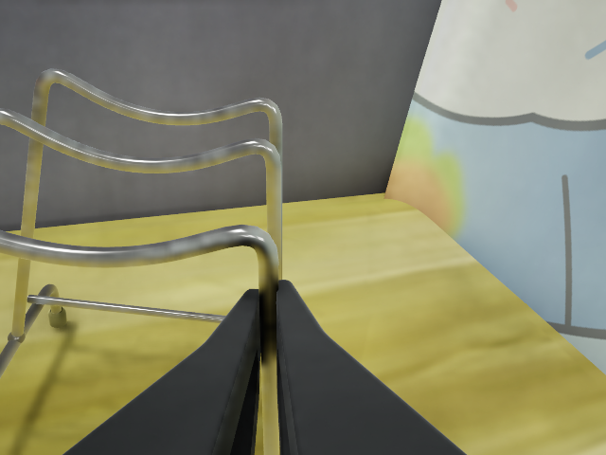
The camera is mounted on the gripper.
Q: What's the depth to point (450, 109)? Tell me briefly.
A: In this image, the depth of point (450, 109) is roughly 363 mm.
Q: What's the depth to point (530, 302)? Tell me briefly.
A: In this image, the depth of point (530, 302) is roughly 315 mm.
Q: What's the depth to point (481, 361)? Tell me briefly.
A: In this image, the depth of point (481, 361) is roughly 269 mm.
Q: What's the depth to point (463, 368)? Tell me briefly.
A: In this image, the depth of point (463, 368) is roughly 263 mm.
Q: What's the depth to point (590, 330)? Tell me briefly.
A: In this image, the depth of point (590, 330) is roughly 282 mm.
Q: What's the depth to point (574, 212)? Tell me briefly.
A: In this image, the depth of point (574, 212) is roughly 285 mm.
